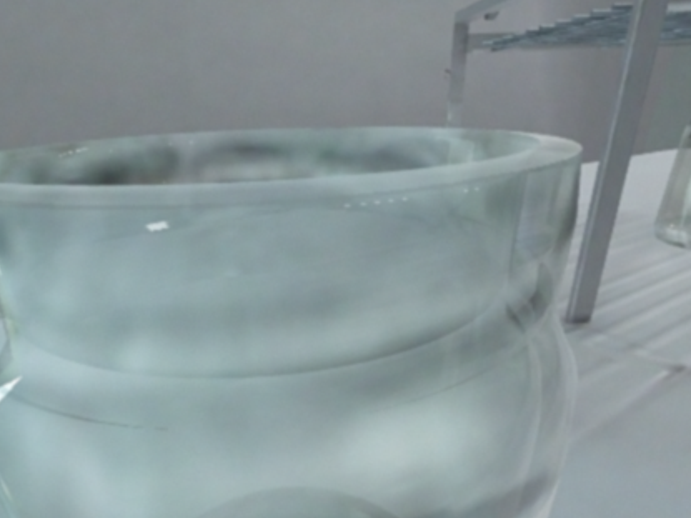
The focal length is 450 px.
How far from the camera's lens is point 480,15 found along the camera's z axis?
39.1 centimetres

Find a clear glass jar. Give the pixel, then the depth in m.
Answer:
(328, 378), 0.027 m

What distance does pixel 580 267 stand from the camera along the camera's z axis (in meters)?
0.251

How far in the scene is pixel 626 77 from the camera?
23.0cm

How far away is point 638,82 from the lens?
231mm
